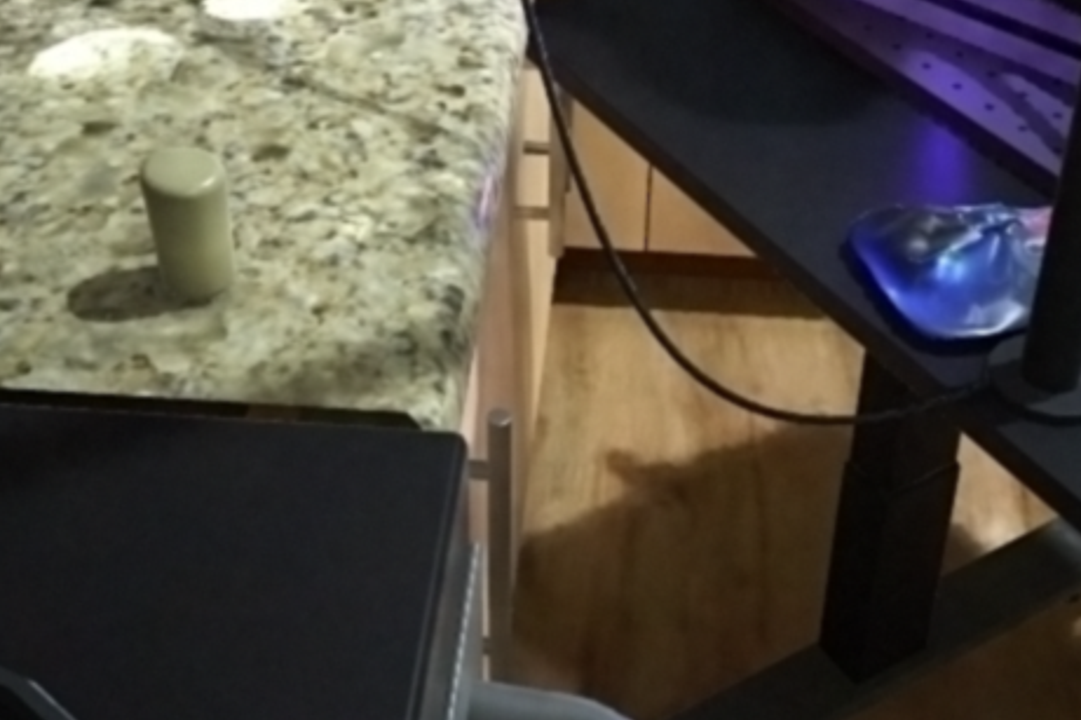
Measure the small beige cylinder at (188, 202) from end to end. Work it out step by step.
Actual span ≈ 5.4 cm
Edge pixels: (176, 148), (210, 297)
Span in the image = √((210 − 176)² + (297 − 148)²) = 153 px
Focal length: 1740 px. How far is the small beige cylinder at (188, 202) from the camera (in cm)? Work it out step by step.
Distance from the camera = focal length × actual span / span in the image = 1740 × 5.4 / 153 = 61.4 cm
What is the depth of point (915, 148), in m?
0.927
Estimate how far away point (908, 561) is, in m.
1.397
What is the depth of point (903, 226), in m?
0.837
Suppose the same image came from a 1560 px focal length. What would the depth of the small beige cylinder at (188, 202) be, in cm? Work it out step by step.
Distance from the camera = focal length × actual span / span in the image = 1560 × 5.4 / 153 = 55.1 cm
